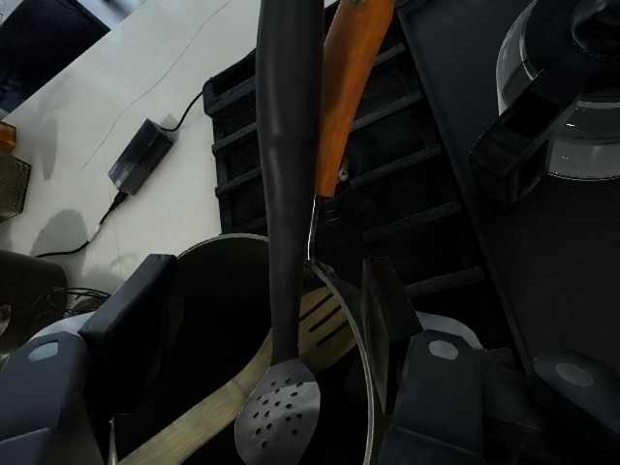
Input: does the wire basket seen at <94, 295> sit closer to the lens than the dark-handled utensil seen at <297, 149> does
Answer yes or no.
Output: no
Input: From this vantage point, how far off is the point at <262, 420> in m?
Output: Seen from the camera, the point at <262, 420> lies at a depth of 0.275 m.
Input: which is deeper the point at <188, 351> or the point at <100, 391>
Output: Depth comparison of the point at <188, 351> and the point at <100, 391>: the farther is the point at <188, 351>.
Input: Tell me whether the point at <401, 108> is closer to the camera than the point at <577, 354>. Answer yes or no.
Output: no
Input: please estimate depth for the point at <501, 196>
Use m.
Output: The z-distance from the camera to the point at <501, 196> is 0.233 m.
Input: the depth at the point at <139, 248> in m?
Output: The point at <139, 248> lies at roughly 0.533 m from the camera.
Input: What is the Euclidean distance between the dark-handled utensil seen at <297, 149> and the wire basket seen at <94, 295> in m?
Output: Going straight from the dark-handled utensil seen at <297, 149> to the wire basket seen at <94, 295> covers 0.444 m.
